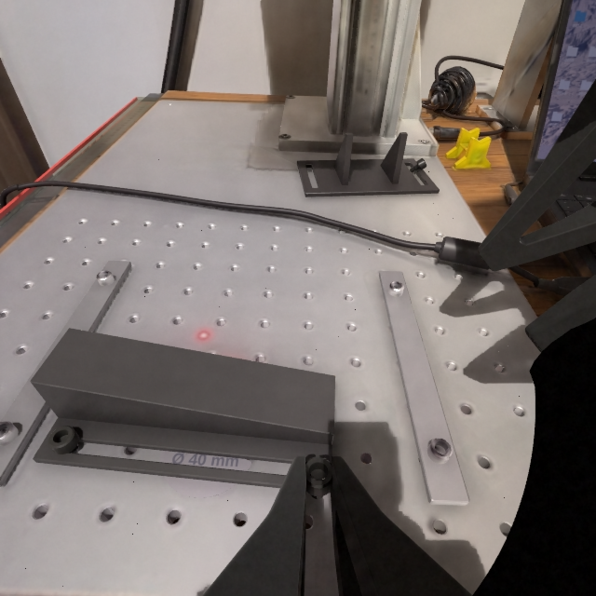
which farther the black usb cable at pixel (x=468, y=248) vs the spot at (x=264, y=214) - The spot at (x=264, y=214).
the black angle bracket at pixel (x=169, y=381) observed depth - 0.16m.
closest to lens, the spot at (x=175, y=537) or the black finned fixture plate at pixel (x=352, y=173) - The spot at (x=175, y=537).
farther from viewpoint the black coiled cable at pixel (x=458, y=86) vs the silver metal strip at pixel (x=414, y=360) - The black coiled cable.
